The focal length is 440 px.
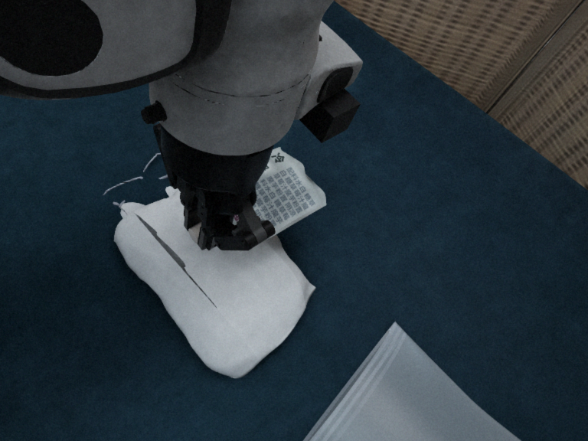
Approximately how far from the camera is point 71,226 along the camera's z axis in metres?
0.482

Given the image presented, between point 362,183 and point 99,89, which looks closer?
point 99,89

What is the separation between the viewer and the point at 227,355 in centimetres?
42.3

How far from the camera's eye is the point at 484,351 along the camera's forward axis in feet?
1.662

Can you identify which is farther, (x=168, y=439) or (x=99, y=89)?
(x=168, y=439)

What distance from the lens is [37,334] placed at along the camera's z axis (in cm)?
42.7

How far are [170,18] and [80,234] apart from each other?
405 millimetres

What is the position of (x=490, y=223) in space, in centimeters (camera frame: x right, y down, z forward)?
(24.7, 0.3, 58.4)

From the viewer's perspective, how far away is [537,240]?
0.584m

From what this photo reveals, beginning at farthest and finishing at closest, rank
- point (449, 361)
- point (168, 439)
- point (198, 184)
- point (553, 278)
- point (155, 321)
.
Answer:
point (553, 278)
point (449, 361)
point (155, 321)
point (168, 439)
point (198, 184)

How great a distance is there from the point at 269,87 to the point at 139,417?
35.2 cm

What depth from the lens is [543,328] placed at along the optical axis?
53.1 cm

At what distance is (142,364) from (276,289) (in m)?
0.152

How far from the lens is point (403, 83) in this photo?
67.0 cm

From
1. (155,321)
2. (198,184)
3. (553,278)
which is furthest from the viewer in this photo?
(553,278)

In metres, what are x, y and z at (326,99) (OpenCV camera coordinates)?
(0.020, -0.078, 0.283)

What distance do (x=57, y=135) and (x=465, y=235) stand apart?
1.724 feet

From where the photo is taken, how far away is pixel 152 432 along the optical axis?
16.18 inches

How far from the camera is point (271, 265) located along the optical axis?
451 millimetres

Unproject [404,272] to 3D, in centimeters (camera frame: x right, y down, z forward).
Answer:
(12.8, 6.0, 53.2)

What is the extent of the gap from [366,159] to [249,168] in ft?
1.149

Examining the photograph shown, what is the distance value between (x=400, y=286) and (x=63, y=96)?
444 mm

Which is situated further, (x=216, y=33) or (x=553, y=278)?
(x=553, y=278)
